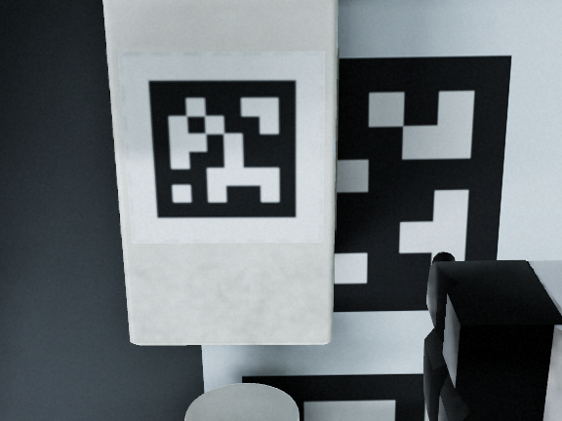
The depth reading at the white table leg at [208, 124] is 113 millimeters.
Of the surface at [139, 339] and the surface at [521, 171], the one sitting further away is the surface at [521, 171].
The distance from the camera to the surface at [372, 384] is 161 millimeters.
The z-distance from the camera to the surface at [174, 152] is 114 millimeters.
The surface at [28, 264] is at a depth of 154 millimeters.
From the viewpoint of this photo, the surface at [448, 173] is 146 millimeters away.
